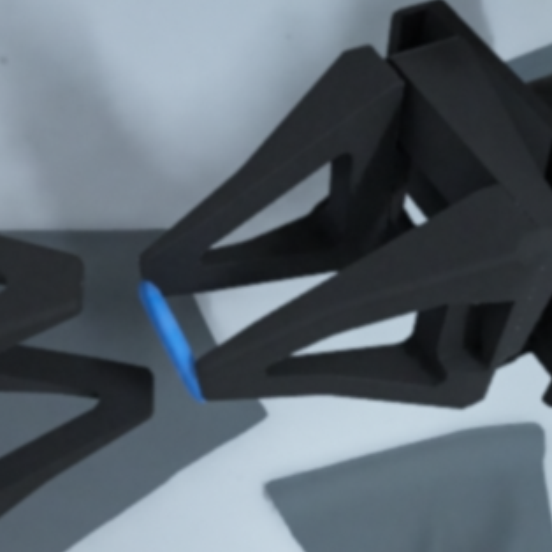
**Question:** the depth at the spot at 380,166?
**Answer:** Approximately 22.3cm.

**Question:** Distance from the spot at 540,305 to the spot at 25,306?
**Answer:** Approximately 11.6cm.

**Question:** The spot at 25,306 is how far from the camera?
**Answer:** Approximately 17.8cm.

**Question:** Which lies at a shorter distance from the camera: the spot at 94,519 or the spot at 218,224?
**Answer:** The spot at 218,224.

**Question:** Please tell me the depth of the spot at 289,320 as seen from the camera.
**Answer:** Approximately 18.2cm.

